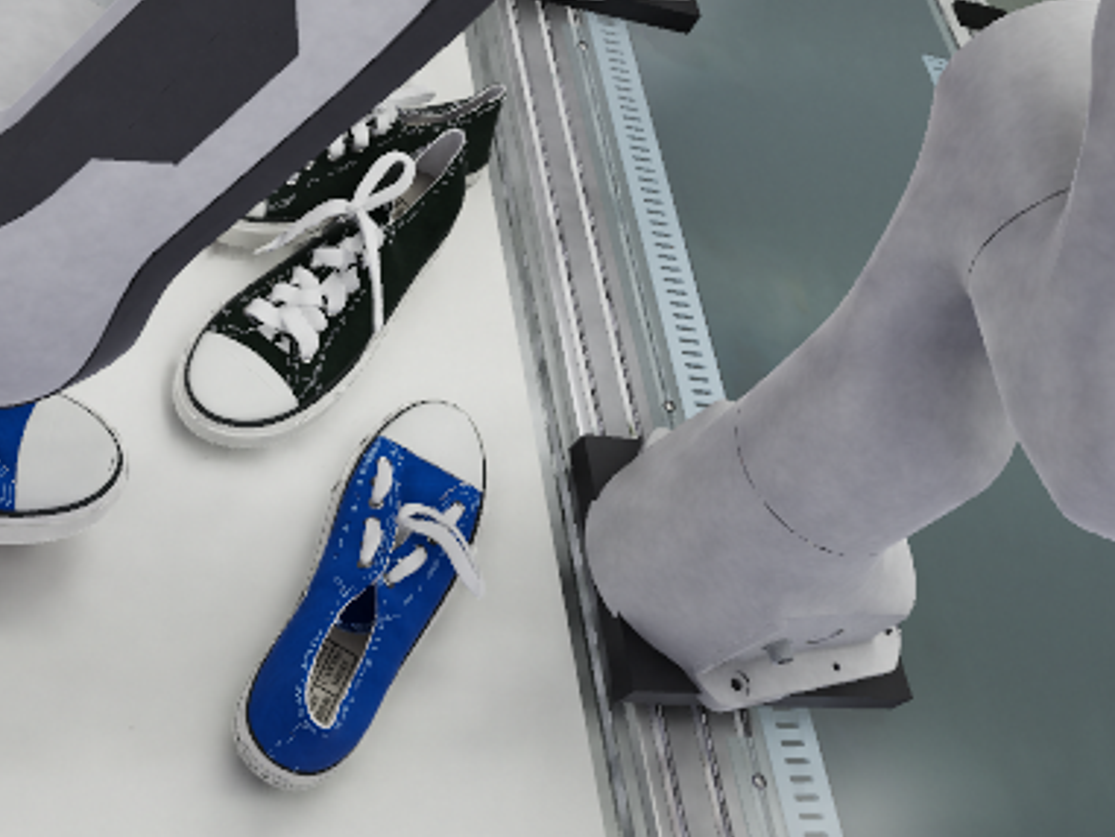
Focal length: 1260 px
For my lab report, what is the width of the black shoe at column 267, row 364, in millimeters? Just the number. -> 90
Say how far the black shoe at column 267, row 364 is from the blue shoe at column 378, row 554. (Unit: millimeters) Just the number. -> 141
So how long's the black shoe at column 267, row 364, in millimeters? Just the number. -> 242
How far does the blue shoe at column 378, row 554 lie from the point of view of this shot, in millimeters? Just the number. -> 668
